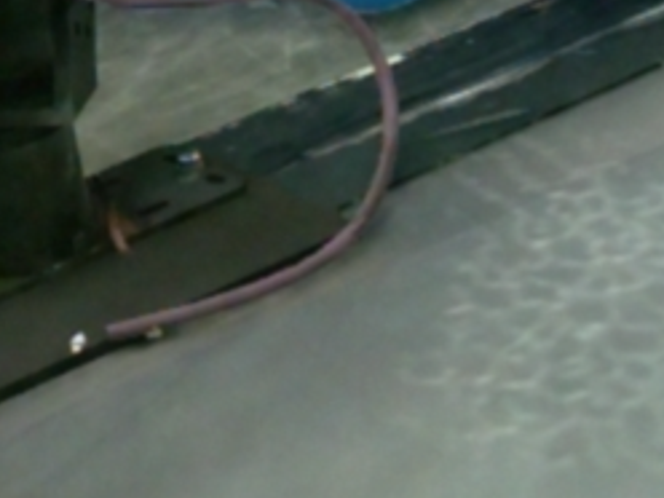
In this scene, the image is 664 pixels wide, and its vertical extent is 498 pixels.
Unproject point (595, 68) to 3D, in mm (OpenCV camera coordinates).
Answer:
(122, -84, 2060)

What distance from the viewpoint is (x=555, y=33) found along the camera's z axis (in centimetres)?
210.4

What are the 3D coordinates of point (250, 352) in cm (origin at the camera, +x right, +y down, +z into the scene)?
(-3.4, 4.3, 186.2)

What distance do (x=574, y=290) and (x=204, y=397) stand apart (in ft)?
0.538

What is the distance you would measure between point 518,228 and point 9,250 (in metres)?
0.221

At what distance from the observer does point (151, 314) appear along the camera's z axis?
188.4 cm

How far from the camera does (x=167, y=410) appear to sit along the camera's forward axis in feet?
5.996

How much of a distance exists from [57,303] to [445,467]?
237 millimetres

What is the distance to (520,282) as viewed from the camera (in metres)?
1.883

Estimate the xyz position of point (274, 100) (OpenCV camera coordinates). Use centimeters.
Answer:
(-2.7, -7.0, 209.7)

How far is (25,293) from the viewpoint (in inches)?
76.00

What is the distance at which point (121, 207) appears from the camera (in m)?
1.984

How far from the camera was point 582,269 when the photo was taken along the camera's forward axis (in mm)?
1886

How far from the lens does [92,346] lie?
1.874 m

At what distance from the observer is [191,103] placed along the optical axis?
2.110 metres
